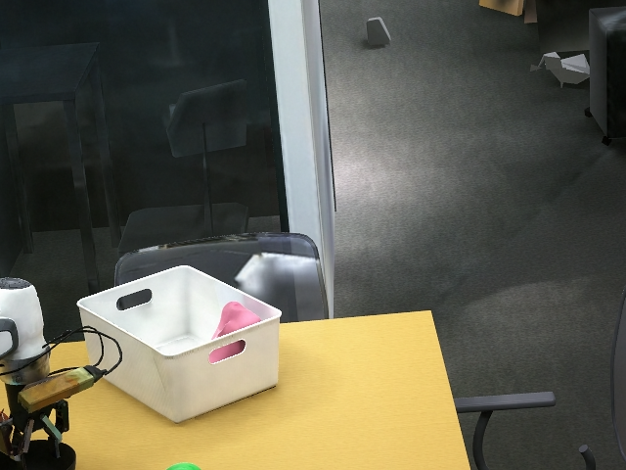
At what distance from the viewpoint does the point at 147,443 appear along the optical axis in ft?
10.402

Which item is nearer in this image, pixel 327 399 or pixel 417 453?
pixel 417 453

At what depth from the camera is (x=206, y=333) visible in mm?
3543

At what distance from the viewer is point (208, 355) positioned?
3211mm

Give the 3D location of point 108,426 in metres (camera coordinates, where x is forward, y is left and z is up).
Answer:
(3.248, 0.402, -0.375)

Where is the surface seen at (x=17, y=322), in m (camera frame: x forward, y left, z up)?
(2.817, 0.504, -0.149)

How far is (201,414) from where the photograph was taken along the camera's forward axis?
3.255 metres

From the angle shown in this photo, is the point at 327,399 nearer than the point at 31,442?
No

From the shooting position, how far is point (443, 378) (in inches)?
130.95

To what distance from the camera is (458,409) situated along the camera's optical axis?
3545 mm

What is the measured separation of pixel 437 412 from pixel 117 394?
2.182 ft

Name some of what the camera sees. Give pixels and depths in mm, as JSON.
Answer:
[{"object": "white plastic bin", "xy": [152, 341], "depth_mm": 3559}]

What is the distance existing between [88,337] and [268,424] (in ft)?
1.549

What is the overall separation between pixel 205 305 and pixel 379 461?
660mm

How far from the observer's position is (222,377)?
3252 millimetres

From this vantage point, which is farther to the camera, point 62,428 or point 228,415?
point 228,415

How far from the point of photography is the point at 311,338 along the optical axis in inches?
139.89

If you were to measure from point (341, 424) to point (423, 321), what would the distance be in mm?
481
